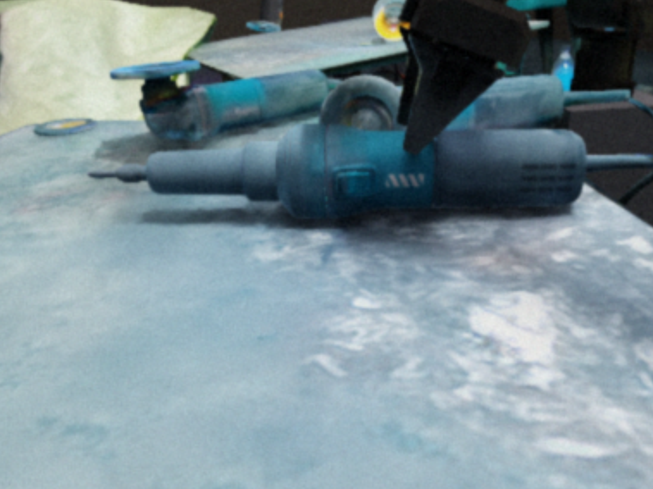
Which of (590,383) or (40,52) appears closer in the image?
(590,383)

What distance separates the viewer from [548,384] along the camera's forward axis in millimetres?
233

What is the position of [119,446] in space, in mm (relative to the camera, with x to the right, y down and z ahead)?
(-81, 80, 218)

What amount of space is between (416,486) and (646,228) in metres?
0.275

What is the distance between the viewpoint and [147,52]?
4.427 feet

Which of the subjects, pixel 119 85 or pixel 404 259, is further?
pixel 119 85

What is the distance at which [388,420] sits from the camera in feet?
0.721

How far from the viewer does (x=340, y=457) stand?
0.671 ft

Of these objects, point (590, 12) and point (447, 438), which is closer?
point (447, 438)

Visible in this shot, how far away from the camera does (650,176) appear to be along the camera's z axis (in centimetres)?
44.1

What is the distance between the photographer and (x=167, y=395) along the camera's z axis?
0.802 feet

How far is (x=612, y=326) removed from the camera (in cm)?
26.9

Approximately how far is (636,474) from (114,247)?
35.0 centimetres

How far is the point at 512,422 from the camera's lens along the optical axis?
0.702 feet

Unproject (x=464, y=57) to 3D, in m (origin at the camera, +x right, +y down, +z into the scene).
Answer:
(0.079, -0.107, 0.315)

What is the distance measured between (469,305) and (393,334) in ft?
0.164

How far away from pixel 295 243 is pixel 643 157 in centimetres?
27.4
